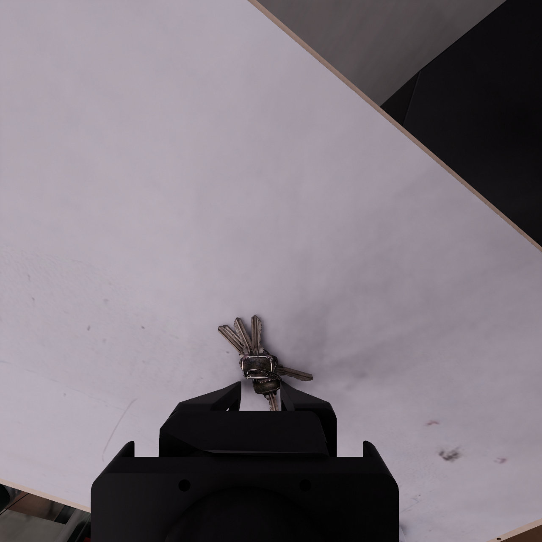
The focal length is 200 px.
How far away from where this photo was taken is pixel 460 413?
0.17 metres

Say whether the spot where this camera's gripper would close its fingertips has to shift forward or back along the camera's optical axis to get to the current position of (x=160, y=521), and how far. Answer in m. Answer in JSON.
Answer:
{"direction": "back", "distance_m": 0.101}

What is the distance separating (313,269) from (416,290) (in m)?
0.07

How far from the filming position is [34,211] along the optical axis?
0.408 ft

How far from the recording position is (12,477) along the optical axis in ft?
0.76

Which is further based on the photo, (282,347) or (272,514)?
(282,347)

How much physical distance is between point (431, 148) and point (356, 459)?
21.24 inches

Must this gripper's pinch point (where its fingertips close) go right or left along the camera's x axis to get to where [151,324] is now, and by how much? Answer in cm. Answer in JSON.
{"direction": "left", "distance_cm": 8.3}

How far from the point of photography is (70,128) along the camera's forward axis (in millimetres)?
108

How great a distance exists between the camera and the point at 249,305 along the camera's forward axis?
0.469ft

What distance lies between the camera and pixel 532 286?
0.430ft

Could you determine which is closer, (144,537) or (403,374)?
(144,537)

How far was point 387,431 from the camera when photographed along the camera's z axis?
185 mm

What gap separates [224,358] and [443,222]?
18.0 cm

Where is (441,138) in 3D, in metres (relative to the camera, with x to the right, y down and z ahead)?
(0.338, -0.264, 0.390)

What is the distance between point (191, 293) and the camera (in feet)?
0.46

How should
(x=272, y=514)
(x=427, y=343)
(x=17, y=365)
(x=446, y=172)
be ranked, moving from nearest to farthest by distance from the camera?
1. (x=272, y=514)
2. (x=446, y=172)
3. (x=427, y=343)
4. (x=17, y=365)

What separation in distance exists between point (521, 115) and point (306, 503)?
671 mm

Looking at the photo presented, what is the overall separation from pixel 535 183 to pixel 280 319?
2.124 feet

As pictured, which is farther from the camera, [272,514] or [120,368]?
[120,368]

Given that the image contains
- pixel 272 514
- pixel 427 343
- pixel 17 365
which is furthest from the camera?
pixel 17 365

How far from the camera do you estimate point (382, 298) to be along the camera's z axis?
0.451ft

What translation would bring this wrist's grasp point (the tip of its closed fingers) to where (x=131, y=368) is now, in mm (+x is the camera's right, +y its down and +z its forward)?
(-110, -17, 1)

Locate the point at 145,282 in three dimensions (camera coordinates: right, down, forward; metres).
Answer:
(-0.089, 0.008, 0.139)

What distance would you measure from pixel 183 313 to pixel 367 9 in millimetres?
857

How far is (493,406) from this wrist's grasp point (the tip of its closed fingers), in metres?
0.20

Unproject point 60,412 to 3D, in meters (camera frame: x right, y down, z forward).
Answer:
(-0.203, 0.137, 0.190)
